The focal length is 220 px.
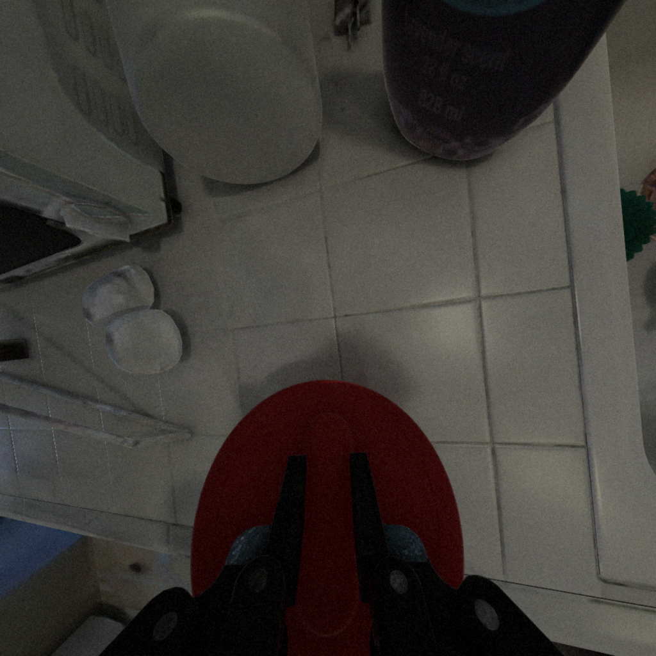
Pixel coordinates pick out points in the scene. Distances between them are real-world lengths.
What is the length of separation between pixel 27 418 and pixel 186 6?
1.013ft

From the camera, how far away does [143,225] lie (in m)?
0.20

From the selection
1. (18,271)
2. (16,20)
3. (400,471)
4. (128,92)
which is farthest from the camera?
(18,271)

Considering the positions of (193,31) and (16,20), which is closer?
(193,31)

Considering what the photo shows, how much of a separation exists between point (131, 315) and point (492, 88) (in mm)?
284

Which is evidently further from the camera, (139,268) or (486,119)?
(139,268)

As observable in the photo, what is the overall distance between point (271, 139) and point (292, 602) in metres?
0.23

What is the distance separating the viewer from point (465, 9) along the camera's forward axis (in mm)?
85

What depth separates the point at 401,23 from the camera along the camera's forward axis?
10.4 centimetres

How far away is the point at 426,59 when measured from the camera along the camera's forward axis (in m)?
0.11

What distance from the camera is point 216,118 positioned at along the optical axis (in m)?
0.13

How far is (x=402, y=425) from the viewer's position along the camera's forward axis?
0.393 ft

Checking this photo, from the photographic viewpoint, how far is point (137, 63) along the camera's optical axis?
102 millimetres

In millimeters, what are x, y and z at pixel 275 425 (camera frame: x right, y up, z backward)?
(-29, -53, -119)

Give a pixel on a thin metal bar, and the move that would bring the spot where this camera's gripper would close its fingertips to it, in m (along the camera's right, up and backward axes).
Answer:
(21, 413), offset (-0.265, -0.008, -0.088)

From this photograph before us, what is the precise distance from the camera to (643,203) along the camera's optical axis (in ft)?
0.83

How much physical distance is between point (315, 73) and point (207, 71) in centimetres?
5.9

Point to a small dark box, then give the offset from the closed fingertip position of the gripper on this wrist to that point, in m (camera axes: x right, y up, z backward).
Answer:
[16,350], offset (-0.446, 0.034, -0.213)

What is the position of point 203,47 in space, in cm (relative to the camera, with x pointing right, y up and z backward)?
(-5.7, 12.8, -10.0)
